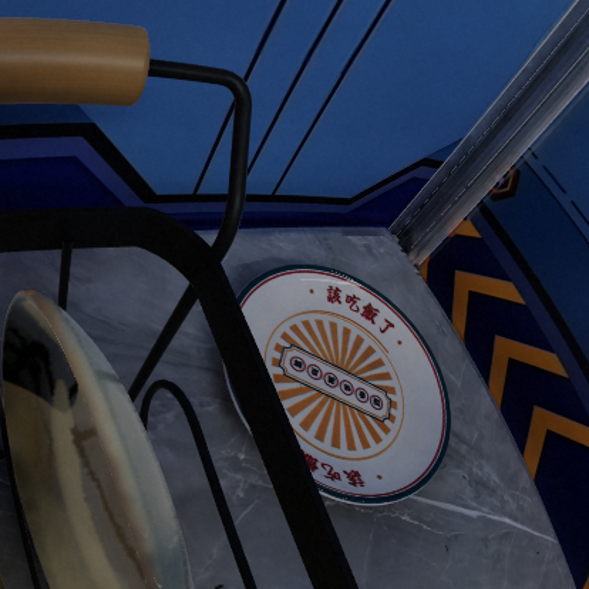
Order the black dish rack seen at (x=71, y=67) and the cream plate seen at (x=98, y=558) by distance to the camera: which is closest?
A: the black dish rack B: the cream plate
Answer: A: the black dish rack
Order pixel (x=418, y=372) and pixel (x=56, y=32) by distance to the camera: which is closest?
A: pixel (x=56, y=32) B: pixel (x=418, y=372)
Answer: A: pixel (x=56, y=32)
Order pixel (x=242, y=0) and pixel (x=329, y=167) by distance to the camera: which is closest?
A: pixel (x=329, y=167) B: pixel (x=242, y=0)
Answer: B: pixel (x=242, y=0)
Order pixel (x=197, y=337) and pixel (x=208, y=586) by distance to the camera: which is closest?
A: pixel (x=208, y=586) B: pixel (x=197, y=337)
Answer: A: pixel (x=208, y=586)
